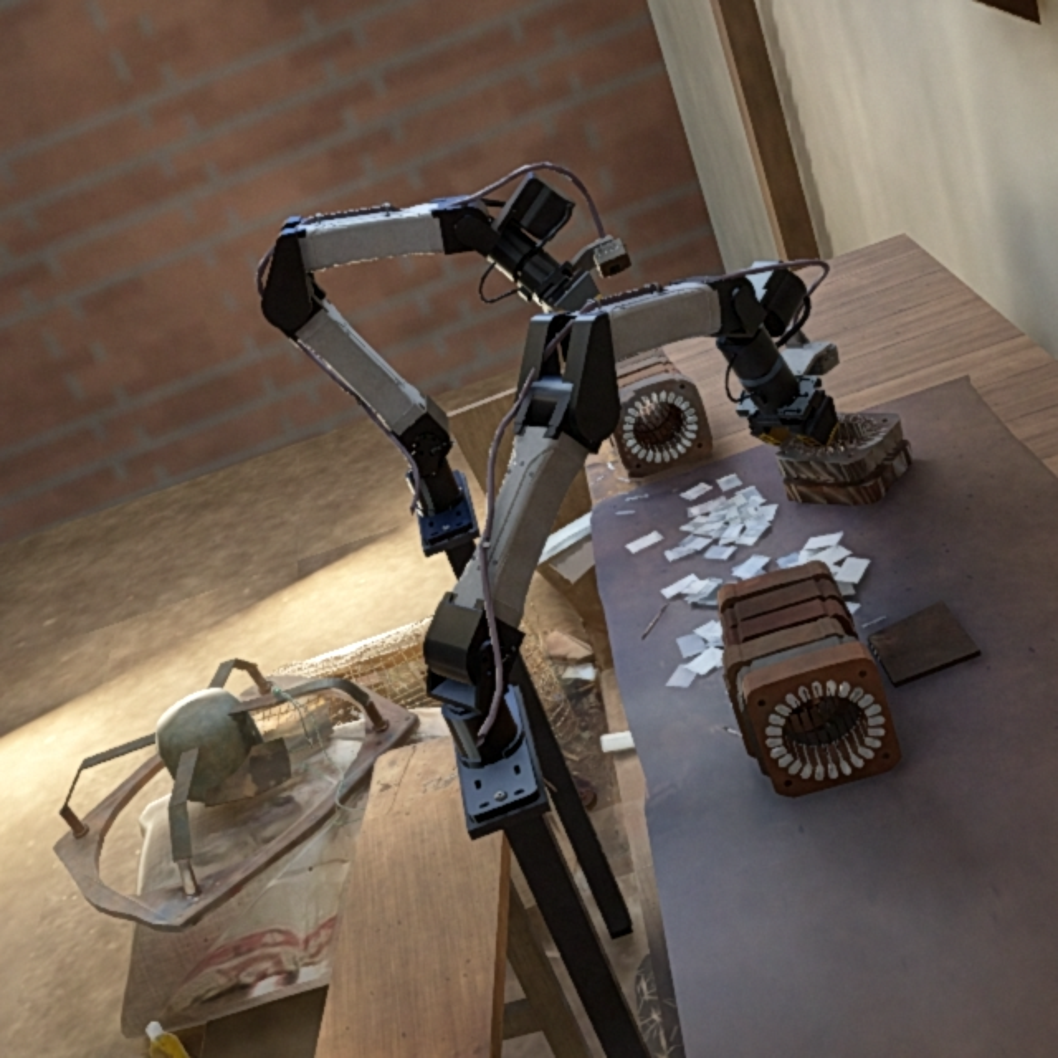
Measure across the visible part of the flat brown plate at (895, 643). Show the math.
Real size ≈ 8.9 cm
Opposite edges: (881, 665), (963, 626)
Apparent size = √((963 - 881)² + (665 - 626)²) = 91 px
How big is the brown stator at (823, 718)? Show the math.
Real size ≈ 11.2 cm
Opposite edges: (757, 737), (887, 701)
Apparent size = √((887 - 757)² + (737 - 701)²) = 135 px
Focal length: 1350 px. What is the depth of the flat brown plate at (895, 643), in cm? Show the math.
Depth = focal length × real size / apparent size = 1350 × 8.9 / 91 = 132.0 cm
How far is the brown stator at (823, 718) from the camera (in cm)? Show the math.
Depth = focal length × real size / apparent size = 1350 × 11.2 / 135 = 112.0 cm
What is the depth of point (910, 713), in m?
1.218
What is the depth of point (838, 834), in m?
1.116
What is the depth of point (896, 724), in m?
1.210
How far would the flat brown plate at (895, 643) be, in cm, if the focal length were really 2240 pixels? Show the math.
Depth = focal length × real size / apparent size = 2240 × 8.9 / 91 = 219.1 cm
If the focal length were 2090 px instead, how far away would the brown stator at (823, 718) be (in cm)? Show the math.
Depth = focal length × real size / apparent size = 2090 × 11.2 / 135 = 173.4 cm
